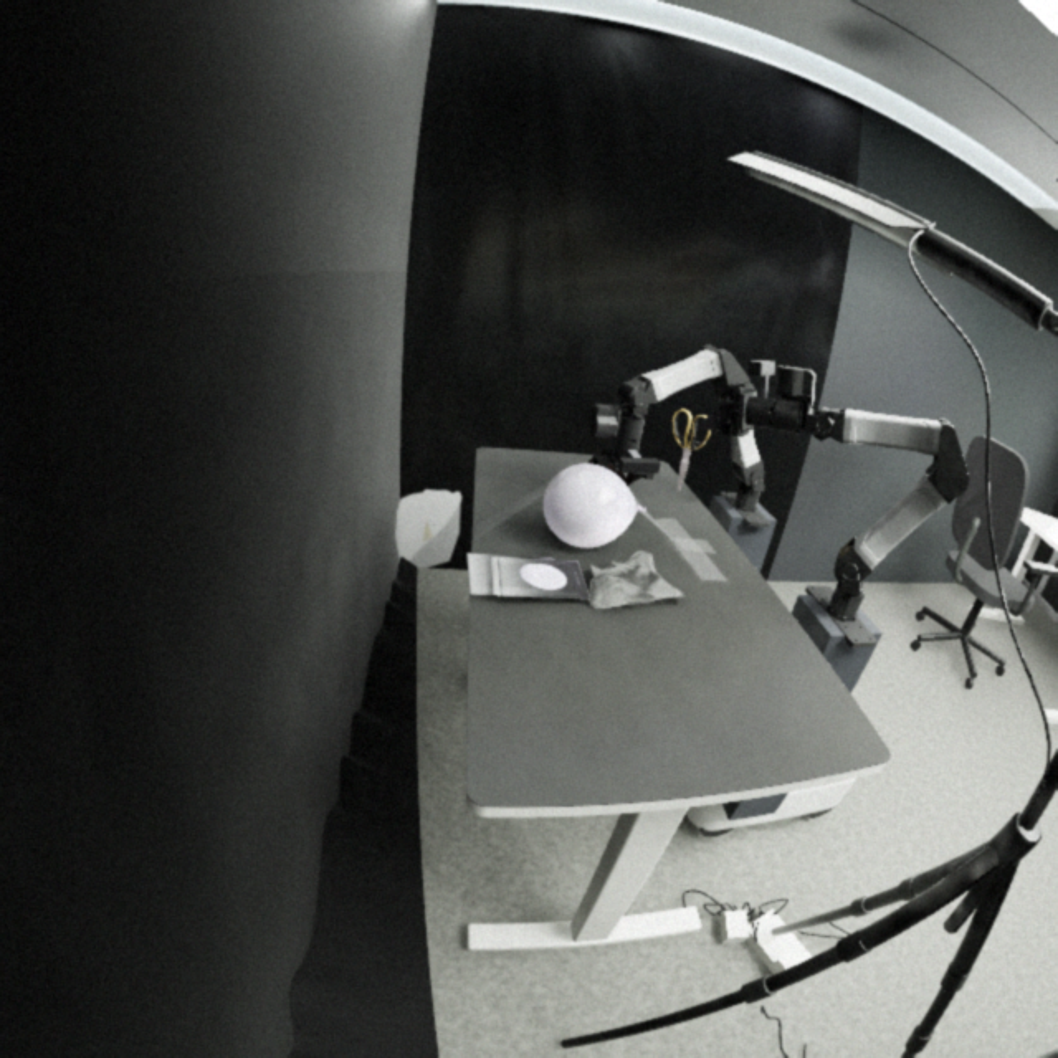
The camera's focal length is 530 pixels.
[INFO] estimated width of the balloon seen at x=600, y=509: 0.167 m
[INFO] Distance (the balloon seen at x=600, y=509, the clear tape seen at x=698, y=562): 0.254 m
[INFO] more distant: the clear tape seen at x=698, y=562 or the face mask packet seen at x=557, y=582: the clear tape
